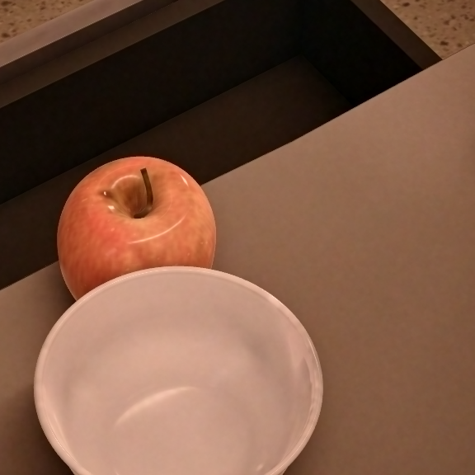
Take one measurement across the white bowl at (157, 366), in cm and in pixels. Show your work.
Physical size ≈ 12.9 cm
Opposite edges: (35, 370), (321, 370)
Size in the image = 321 − 35 = 286 px
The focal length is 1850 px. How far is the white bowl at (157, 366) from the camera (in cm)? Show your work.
Depth = focal length × physical size / size in the image = 1850 × 12.9 / 286 = 83.4 cm
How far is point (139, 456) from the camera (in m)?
0.877
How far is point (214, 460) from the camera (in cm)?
87.5
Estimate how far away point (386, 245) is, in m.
0.967
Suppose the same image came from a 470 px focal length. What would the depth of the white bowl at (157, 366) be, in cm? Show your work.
Depth = focal length × physical size / size in the image = 470 × 12.9 / 286 = 21.2 cm
